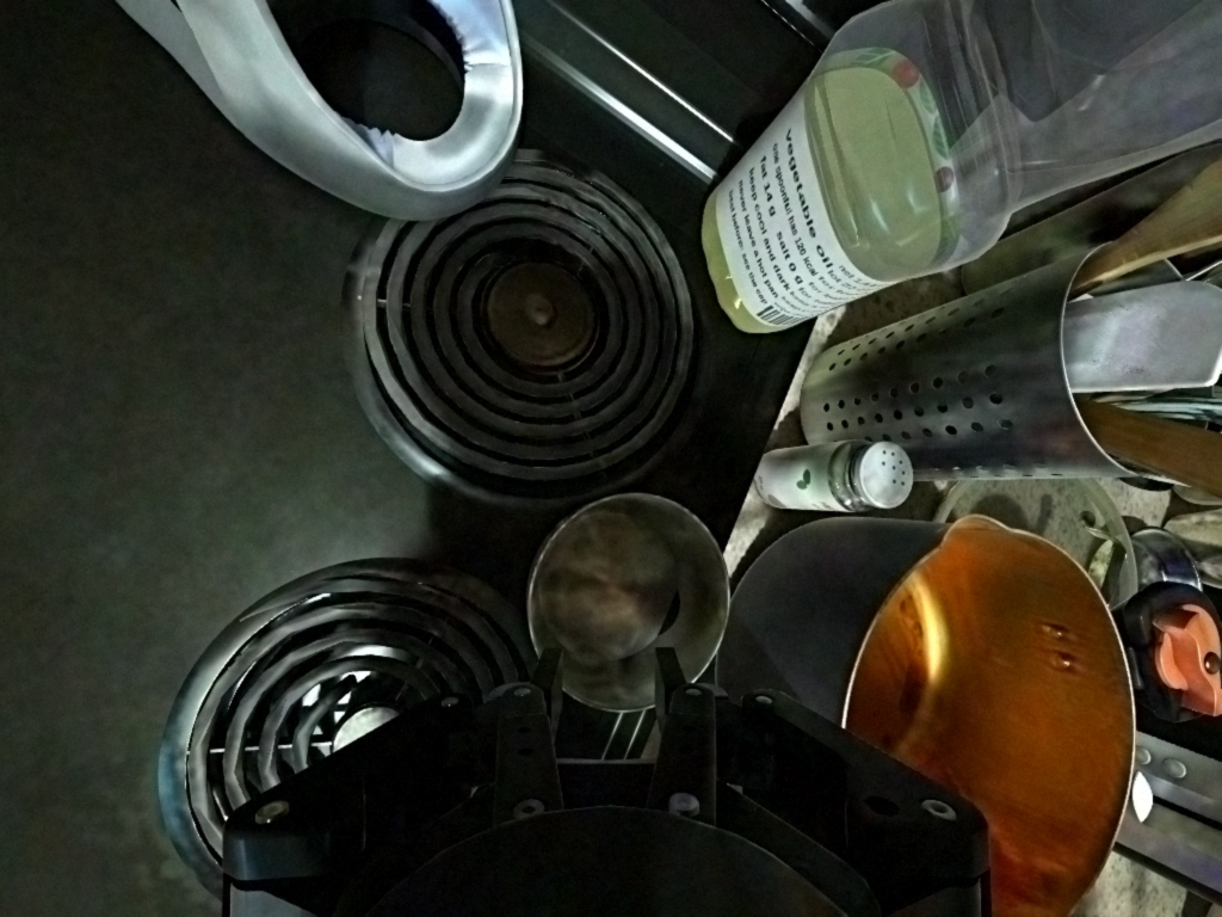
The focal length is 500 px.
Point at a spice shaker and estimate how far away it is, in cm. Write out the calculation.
Location: (803, 469)
Endpoints: (833, 441), (833, 510)
Span in the image = 510 - 441 = 69 px
Physical span ≈ 4.4 cm
Depth = focal length × physical span / span in the image = 500 × 4.4 / 69 = 31.9 cm
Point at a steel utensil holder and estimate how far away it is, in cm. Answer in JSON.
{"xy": [1055, 445], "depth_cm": 24.6}
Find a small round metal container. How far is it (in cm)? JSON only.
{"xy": [604, 597], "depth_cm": 29.1}
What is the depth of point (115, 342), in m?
0.231
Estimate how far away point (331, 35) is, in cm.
26.8
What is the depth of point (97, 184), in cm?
23.2
